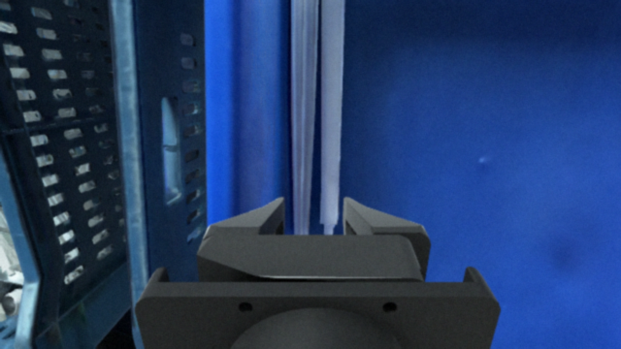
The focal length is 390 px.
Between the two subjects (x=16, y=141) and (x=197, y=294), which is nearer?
(x=197, y=294)

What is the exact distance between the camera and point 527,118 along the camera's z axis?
254 mm

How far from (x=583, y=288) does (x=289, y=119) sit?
23.8cm

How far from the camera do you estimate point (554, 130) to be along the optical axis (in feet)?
0.833

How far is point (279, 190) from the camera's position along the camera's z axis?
0.882 ft

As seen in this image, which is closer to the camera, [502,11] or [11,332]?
[502,11]

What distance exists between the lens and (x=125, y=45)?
24.8cm

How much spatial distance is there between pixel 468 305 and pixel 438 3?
0.199 m

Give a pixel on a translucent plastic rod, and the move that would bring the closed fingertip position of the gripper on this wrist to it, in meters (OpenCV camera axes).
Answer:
[303,38], offset (-0.006, -0.100, 0.023)

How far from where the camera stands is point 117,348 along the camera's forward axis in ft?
1.704

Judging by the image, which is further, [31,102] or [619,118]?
[31,102]

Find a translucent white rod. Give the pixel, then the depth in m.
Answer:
(329, 172), 0.255 m

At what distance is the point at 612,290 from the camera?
275 mm

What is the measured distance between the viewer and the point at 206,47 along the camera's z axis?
0.177m

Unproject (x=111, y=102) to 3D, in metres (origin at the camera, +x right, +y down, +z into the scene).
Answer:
(-0.242, -0.088, 0.476)

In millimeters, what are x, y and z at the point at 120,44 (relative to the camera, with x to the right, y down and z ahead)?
(-120, -83, 248)

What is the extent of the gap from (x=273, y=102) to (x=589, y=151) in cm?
20.7

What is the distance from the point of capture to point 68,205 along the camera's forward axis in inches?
15.10

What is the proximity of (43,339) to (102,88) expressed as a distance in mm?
274
